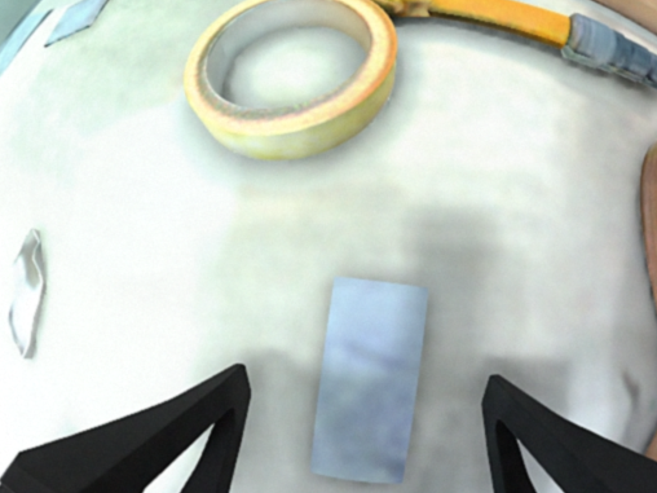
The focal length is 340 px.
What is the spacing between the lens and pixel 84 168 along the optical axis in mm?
157

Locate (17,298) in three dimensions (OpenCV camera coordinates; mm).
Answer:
(-180, 28, 139)

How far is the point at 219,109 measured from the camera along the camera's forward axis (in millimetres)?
126

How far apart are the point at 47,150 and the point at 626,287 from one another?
0.334m

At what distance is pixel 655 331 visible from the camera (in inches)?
4.04

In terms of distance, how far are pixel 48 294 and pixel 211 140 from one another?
123 millimetres

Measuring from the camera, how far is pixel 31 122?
0.180 metres

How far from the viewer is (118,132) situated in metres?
0.160

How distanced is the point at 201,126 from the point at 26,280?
0.436 ft

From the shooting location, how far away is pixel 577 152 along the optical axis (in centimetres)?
12.7

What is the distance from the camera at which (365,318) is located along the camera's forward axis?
11.8 centimetres

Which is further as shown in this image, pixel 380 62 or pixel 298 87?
pixel 298 87

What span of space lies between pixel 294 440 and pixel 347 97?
0.427 feet

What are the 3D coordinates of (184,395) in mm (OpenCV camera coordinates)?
(-37, 37, 76)

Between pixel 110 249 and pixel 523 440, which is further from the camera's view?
pixel 110 249

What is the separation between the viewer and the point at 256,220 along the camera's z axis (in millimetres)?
136
